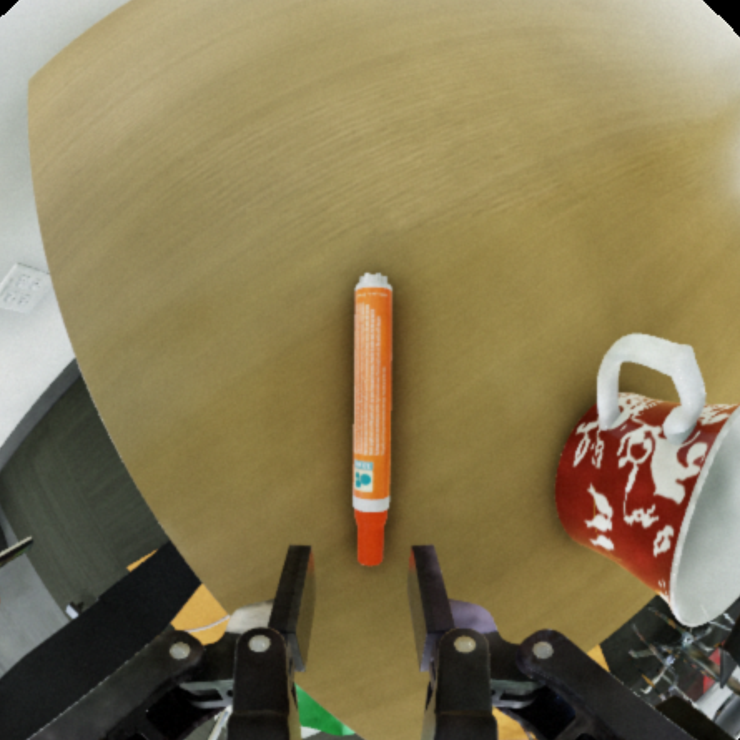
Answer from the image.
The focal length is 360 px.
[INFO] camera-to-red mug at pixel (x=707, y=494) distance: 0.121 m
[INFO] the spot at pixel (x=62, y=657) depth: 0.159 m
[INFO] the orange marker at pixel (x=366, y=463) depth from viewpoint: 0.147 m
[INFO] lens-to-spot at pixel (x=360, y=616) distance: 0.160 m
